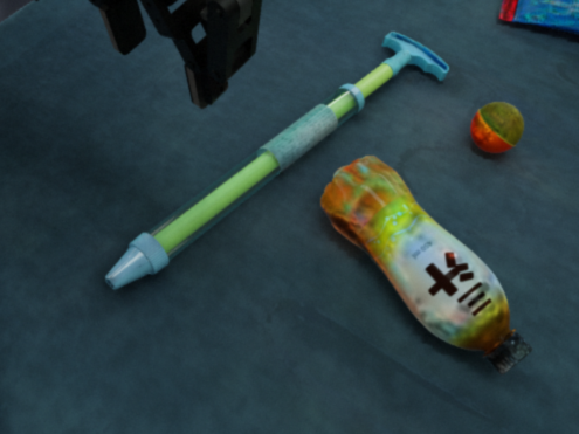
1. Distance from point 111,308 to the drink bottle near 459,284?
25.8 centimetres.
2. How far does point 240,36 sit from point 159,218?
25.1 centimetres.
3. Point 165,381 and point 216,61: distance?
24.0 centimetres.
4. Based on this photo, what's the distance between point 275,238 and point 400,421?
17.7 centimetres.
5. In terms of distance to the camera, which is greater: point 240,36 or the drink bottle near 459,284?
The drink bottle near 459,284.
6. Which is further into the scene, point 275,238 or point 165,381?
Point 275,238.
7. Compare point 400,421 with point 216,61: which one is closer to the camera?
Point 216,61.
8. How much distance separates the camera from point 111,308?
45.7 centimetres.
